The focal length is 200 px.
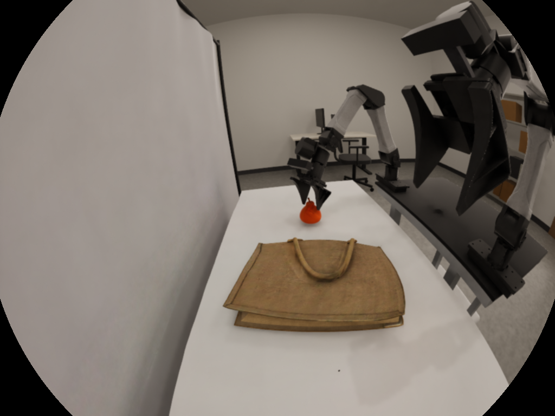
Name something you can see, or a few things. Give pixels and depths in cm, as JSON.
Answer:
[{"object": "brown bag", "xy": [292, 273], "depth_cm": 46.9}]

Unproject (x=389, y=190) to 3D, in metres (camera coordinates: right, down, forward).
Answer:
(0.486, -0.076, 0.779)

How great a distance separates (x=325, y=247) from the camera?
53.6cm

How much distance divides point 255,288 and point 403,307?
1.057 feet

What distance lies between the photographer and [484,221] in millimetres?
461

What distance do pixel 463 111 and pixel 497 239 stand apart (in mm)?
393

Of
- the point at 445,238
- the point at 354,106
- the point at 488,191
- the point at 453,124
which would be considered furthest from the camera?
the point at 354,106

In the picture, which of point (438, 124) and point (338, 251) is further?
point (338, 251)

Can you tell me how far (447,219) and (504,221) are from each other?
1.040 feet

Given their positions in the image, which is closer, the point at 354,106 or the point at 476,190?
the point at 476,190

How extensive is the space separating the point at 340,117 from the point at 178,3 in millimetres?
901

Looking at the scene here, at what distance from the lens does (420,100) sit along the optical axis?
0.17 meters

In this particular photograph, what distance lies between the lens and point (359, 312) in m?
0.34

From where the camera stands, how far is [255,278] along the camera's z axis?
456 mm

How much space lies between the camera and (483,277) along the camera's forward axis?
282 millimetres

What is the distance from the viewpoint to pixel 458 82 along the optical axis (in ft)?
0.33

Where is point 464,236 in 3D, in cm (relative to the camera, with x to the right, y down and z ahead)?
(57.4, 8.9, 42.5)

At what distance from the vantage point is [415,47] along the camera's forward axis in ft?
0.43
